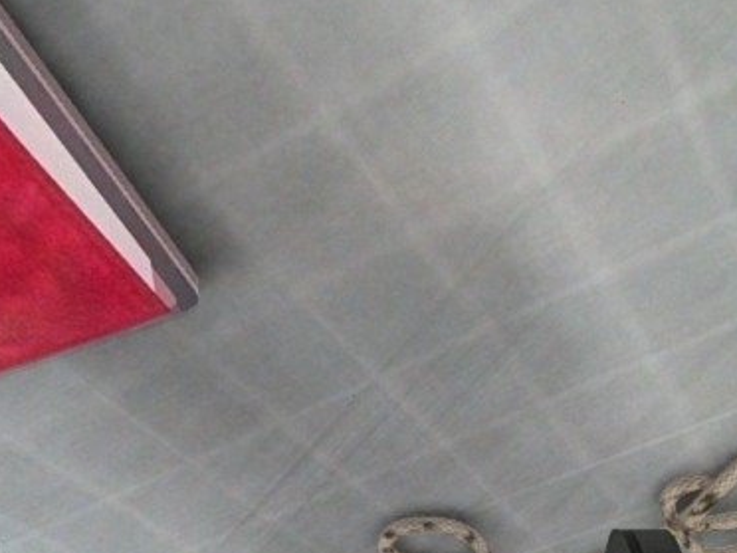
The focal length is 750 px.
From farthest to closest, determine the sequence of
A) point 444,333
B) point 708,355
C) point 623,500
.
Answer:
point 623,500 → point 708,355 → point 444,333

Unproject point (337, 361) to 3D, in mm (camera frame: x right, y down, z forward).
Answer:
(-10, 27, 245)

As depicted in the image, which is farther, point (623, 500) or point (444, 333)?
point (623, 500)

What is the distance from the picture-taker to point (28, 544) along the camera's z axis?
301 mm

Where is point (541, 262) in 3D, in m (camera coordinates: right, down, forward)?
(0.051, -0.004, 0.223)

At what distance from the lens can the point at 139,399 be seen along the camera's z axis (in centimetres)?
24.8

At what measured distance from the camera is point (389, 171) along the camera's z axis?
0.20 m

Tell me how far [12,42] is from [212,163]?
55 millimetres

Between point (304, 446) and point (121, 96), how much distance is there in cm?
15.1

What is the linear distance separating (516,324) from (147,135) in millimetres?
128

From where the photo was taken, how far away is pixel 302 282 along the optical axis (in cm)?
21.9

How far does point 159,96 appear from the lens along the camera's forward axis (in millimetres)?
172

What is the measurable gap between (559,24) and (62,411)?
195 millimetres

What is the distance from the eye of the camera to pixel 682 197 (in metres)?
0.21

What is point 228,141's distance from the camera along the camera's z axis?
0.18 m

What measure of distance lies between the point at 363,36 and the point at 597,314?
0.12 meters

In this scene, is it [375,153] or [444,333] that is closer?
[375,153]

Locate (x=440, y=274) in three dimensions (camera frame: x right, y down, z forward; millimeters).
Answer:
(21, -1, 223)

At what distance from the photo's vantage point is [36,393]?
9.48 inches

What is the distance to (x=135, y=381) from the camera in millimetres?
242

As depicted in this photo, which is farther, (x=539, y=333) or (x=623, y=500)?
(x=623, y=500)

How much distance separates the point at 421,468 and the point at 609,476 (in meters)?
0.08

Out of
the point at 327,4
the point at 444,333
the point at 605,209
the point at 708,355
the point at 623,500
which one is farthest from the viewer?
the point at 623,500
